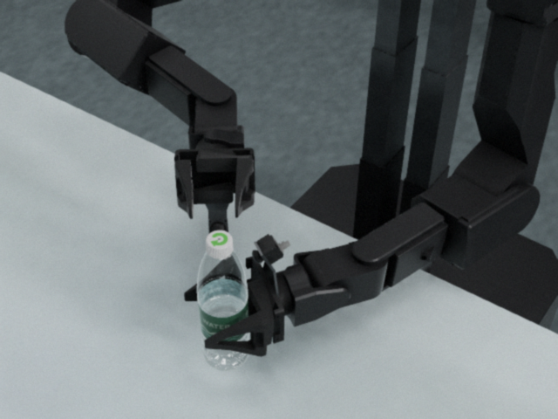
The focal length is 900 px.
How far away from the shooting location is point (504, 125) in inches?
48.59

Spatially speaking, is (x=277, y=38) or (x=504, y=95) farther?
(x=277, y=38)

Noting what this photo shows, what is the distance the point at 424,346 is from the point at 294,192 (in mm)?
1265

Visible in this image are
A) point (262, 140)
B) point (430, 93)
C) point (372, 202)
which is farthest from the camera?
point (262, 140)

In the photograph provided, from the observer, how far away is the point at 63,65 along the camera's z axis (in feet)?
9.368

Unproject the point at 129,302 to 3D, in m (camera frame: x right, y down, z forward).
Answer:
(-0.211, 0.131, 1.265)

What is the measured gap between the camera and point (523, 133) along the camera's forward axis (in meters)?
1.220

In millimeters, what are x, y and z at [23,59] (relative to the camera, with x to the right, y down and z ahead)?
(-822, -480, 2875)

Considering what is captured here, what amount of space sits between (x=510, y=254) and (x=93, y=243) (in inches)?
39.35

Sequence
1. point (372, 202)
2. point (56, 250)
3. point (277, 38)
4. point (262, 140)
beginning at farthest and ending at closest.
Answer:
point (277, 38) → point (262, 140) → point (372, 202) → point (56, 250)

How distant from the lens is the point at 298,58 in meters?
2.887

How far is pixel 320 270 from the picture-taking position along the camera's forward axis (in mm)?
1157

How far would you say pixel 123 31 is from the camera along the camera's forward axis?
1.303 meters

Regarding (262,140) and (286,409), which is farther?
(262,140)

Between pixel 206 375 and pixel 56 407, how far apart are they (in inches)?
7.67

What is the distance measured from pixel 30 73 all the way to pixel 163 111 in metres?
0.472

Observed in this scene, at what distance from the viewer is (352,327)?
1235 millimetres

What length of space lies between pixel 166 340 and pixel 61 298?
0.561 ft

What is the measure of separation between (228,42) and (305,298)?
194.9 centimetres

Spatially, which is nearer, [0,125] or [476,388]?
[476,388]

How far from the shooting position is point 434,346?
121.4cm

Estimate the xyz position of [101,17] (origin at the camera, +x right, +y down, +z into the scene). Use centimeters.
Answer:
(-26.4, -28.6, 133.0)

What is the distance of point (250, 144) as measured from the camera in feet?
8.487
